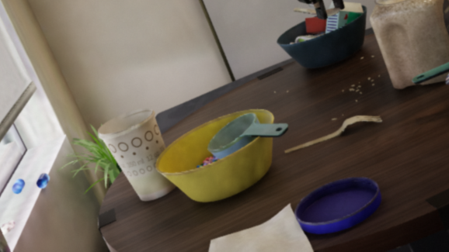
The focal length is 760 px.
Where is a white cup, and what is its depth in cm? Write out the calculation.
Pixel: (123, 138)
Opposite edges: (123, 114), (149, 200)
Size in pixels = sqrt((149 - 123)^2 + (200 - 114)^2) = 90 px
Actual size ≈ 13.8 cm
Depth = focal length * actual size / size in pixels = 760 * 13.8 / 90 = 116.5 cm
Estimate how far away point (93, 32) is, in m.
2.804
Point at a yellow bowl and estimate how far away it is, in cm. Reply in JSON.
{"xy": [232, 179], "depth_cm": 98.7}
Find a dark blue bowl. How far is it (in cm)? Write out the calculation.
Pixel: (336, 42)
Opposite edges: (285, 51), (364, 30)
Size in pixels = sqrt((364 - 285)^2 + (51 - 30)^2) = 82 px
Actual size ≈ 14.7 cm
Depth = focal length * actual size / size in pixels = 760 * 14.7 / 82 = 136.2 cm
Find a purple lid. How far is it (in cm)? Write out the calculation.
Pixel: (325, 202)
Opposite edges: (298, 221), (379, 189)
Size in pixels = sqrt((379 - 298)^2 + (221 - 189)^2) = 87 px
Actual size ≈ 9.5 cm
Depth = focal length * actual size / size in pixels = 760 * 9.5 / 87 = 83.0 cm
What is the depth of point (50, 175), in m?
2.210
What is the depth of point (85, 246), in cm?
228.0
